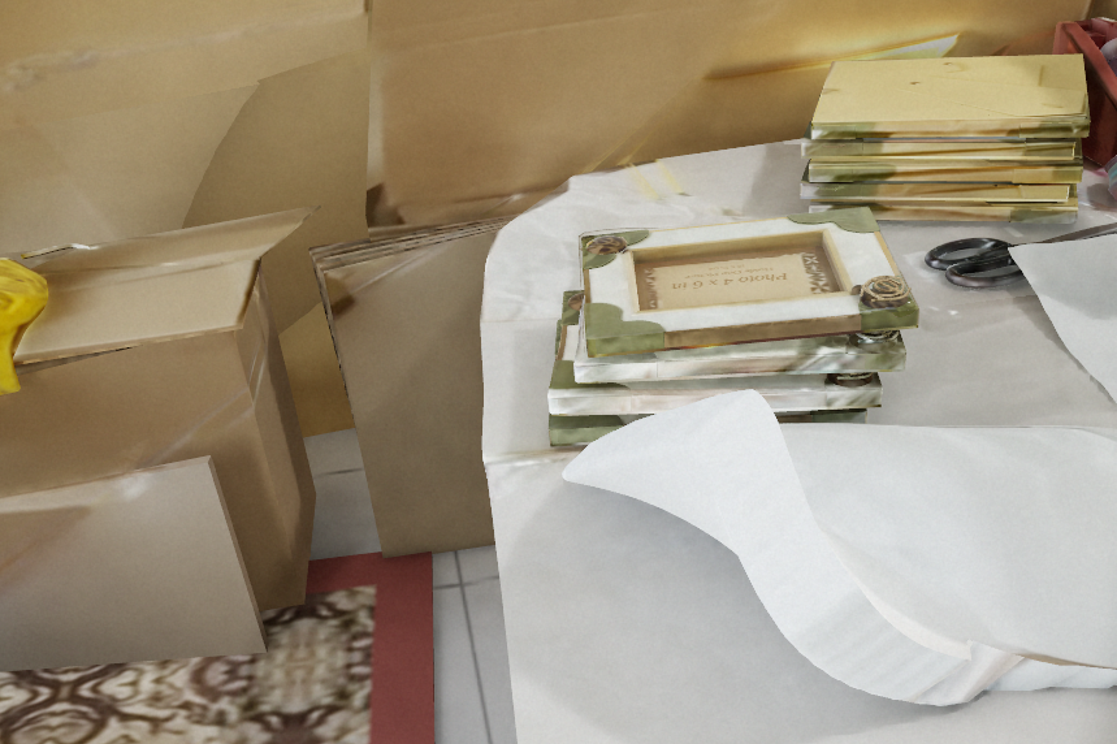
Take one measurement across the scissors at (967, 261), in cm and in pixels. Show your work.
Real size ≈ 7.0 cm
Endpoints: (924, 256), (1008, 266)
Apparent size = √((1008 − 924)² + (266 − 256)²) = 85 px
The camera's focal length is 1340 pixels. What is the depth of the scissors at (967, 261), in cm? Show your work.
Depth = focal length × real size ÷ apparent size = 1340 × 7.0 ÷ 85 = 110.4 cm
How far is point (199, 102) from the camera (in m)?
1.81
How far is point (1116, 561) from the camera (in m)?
0.81
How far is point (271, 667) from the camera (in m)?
1.60
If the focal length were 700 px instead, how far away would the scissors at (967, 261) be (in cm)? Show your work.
Depth = focal length × real size ÷ apparent size = 700 × 7.0 ÷ 85 = 57.6 cm
